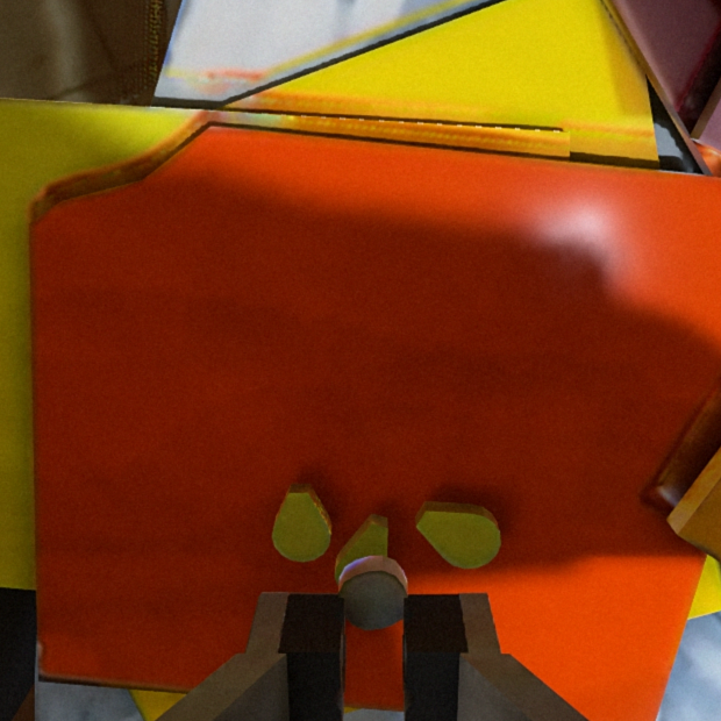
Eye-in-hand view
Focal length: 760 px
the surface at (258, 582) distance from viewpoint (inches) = 6.7
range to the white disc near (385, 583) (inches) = 5.0
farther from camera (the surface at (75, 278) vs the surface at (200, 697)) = surface at (75, 278)
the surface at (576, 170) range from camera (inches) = 5.4
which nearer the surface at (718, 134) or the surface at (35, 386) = surface at (718, 134)
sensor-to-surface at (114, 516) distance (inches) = 6.5
